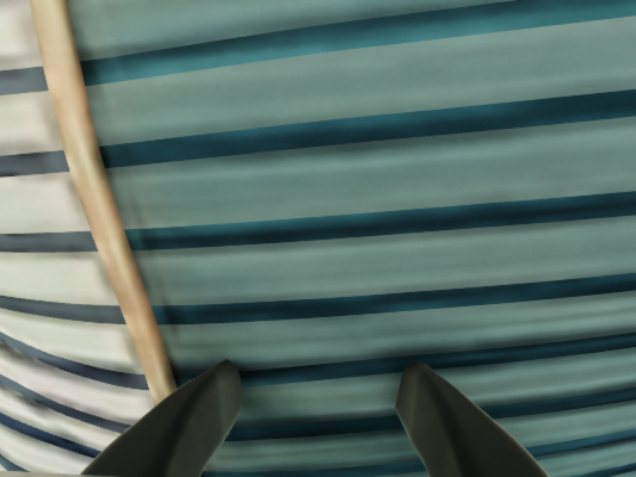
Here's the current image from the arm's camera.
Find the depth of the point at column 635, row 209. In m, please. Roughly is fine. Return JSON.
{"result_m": 0.14}
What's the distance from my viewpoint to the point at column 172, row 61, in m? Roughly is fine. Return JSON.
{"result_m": 0.14}
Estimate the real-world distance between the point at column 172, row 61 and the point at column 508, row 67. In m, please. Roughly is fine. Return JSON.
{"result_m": 0.09}
